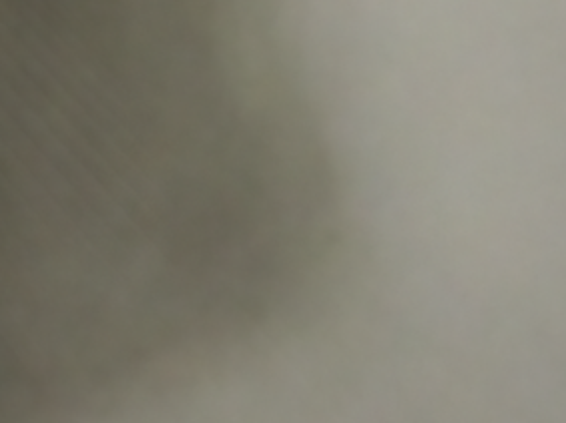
Operator: Please determine how far apart the spot at column 153, row 211 and the spot at column 119, row 57 are. Answer in m.
Robot: 0.034 m
Operator: please estimate depth for the spot at column 153, row 211
Answer in m.
Robot: 0.220 m
Operator: Tell me if the spot at column 157, row 323 is beyond 0.4 m from the camera. Write 1 for yes and 0 for no.
Robot: 0
Operator: What is the direct line distance between the spot at column 1, row 37 and the spot at column 201, row 231 (m)?
Robot: 0.060 m
Operator: dist the spot at column 277, row 135 to the spot at column 157, row 323 (m)?
Robot: 0.050 m
